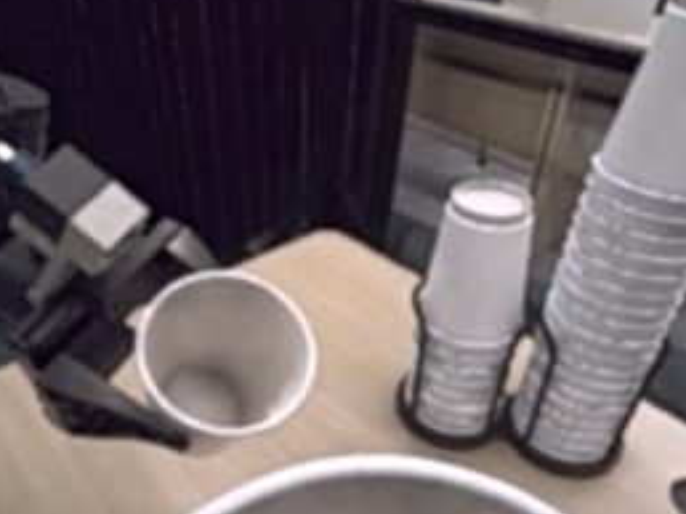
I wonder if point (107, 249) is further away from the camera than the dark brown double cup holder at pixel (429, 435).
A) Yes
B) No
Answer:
B)
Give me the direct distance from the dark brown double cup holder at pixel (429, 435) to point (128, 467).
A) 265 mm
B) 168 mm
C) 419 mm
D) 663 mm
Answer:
A)
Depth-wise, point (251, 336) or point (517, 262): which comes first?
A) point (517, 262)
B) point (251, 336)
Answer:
B)
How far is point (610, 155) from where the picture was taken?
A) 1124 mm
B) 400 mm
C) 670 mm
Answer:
B)
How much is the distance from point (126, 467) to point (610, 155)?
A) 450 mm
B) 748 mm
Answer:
A)
